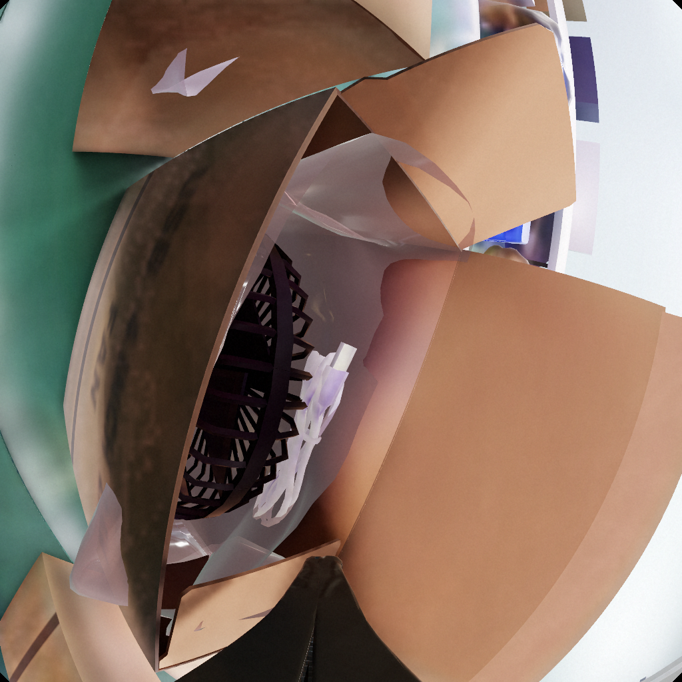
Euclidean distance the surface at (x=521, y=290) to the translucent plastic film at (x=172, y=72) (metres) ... 0.155
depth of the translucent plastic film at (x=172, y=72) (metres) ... 0.080
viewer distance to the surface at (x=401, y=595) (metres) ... 0.109
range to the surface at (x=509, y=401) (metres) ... 0.106
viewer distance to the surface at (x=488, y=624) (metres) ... 0.086
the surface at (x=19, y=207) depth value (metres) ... 0.141
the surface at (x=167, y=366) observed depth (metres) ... 0.068
